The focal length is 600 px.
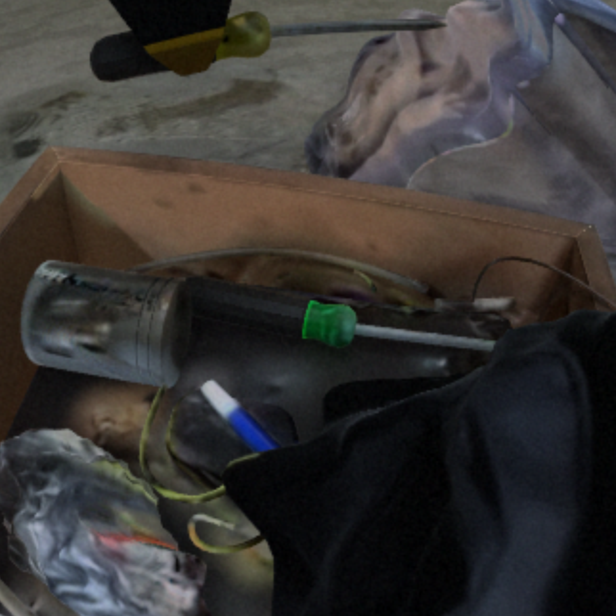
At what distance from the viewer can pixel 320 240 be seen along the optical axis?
35.6 centimetres

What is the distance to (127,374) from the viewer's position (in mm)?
291

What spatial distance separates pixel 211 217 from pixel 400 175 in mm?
137

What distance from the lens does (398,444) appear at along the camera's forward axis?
0.628 ft

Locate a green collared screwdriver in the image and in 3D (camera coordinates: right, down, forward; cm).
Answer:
(230, 308), at (-4.3, 0.0, 33.5)

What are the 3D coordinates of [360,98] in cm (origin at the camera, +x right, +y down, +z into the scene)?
(3.5, -16.0, 44.3)

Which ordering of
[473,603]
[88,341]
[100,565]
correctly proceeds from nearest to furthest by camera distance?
[473,603]
[100,565]
[88,341]

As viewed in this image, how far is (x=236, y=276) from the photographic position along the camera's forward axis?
386 millimetres

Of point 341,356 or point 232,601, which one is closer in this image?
point 232,601

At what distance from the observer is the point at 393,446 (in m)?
0.191

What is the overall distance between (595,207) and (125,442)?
36.1cm

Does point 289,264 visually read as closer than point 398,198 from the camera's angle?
No

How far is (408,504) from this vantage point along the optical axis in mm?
173

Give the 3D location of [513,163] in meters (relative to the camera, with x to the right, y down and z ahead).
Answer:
(0.129, -0.094, 0.363)

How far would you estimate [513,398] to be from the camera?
6.01 inches

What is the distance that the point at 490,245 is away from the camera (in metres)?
0.342

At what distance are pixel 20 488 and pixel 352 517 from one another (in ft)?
0.446

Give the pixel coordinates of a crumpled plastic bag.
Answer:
[67,500]

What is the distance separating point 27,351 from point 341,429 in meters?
0.176

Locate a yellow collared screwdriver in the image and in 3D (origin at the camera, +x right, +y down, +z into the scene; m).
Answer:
(249, 31), at (-0.033, -0.132, 0.271)
